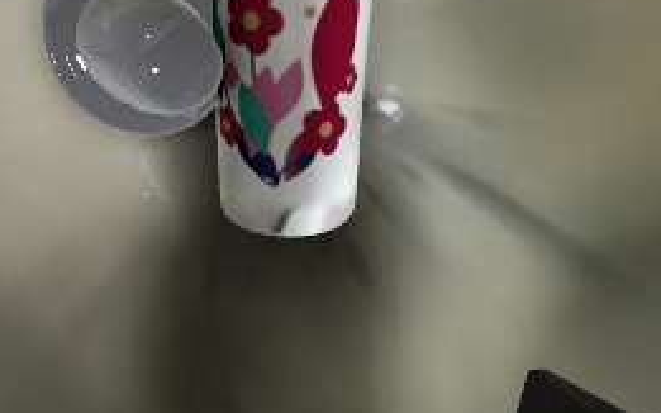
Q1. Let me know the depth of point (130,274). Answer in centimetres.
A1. 33.8

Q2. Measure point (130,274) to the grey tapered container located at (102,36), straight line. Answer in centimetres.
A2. 13.2

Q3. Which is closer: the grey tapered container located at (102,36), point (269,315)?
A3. grey tapered container located at (102,36)

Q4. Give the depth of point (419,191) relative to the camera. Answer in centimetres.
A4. 36.3

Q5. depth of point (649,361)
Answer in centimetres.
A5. 30.7

